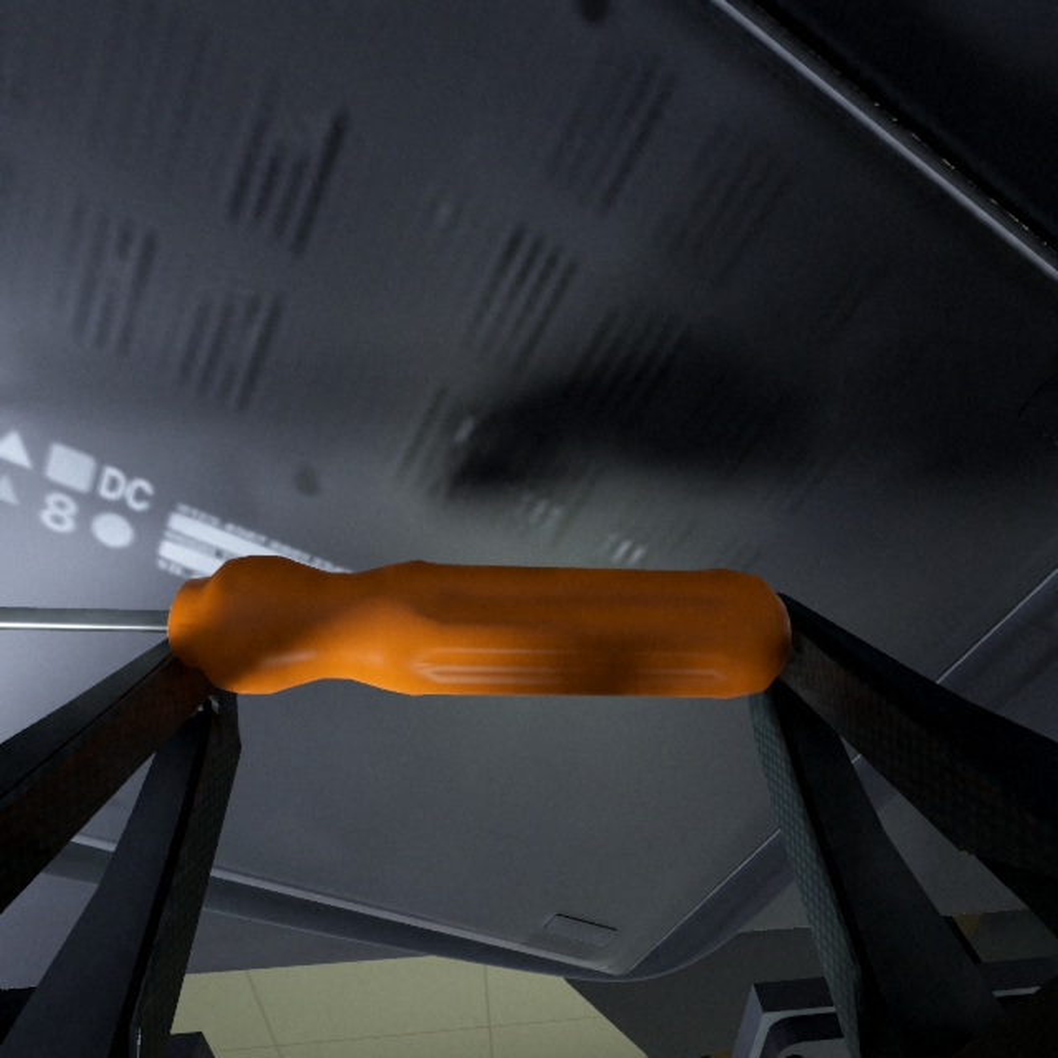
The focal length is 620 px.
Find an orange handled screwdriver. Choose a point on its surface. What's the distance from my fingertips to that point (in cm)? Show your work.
Where the fingertips would meet: pixel (492, 639), depth ≈ 10.1 cm
Orange handled screwdriver: pixel (604, 630), depth ≈ 8.3 cm
Forward = object depth - fingertip depth = 8.3 - 10.1 = -1.8 cm
Right of the fingertips ≈ 1.6 cm
Down from the fingertips ≈ -0.4 cm
Straight-line distance = √(forward² + right² + down²) = √((-1.8)² + 1.6² + (-0.4)²) = 2.4 cm
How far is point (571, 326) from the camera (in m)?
0.110
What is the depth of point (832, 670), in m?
0.079
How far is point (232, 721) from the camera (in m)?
0.097
